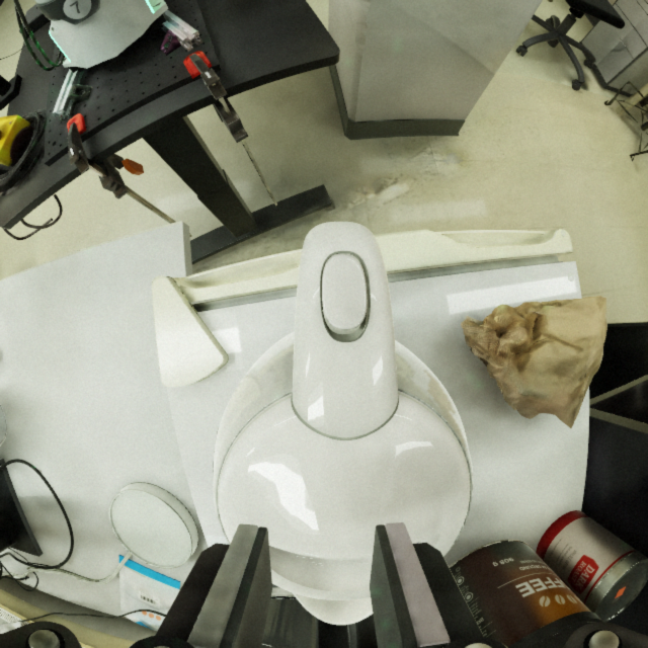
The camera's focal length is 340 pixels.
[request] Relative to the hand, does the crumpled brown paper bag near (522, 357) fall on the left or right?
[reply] That's right.
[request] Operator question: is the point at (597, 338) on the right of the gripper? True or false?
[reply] True
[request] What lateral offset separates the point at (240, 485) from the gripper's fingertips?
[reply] About 0.030 m to the left.
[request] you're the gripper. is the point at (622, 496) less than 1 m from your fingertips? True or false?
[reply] True
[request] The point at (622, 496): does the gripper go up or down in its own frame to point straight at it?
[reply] Move down.
